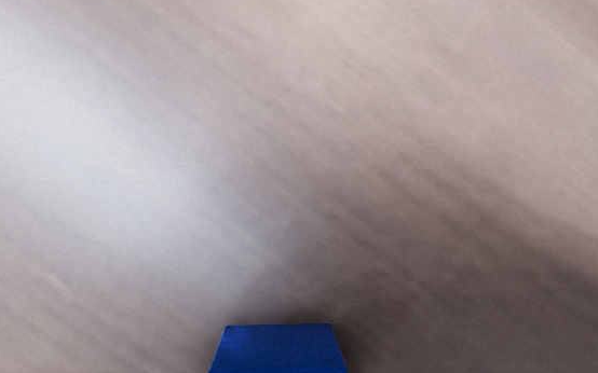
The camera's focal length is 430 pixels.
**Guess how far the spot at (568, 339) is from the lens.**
The depth is 10.4 centimeters.

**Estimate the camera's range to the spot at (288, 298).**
10.1 centimeters from the camera.

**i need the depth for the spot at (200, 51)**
That's 9.9 centimeters.

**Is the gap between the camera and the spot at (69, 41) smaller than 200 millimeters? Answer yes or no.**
Yes.

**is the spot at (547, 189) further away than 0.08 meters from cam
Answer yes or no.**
Yes.

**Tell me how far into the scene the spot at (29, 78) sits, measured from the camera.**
Estimated at 9.7 centimeters.

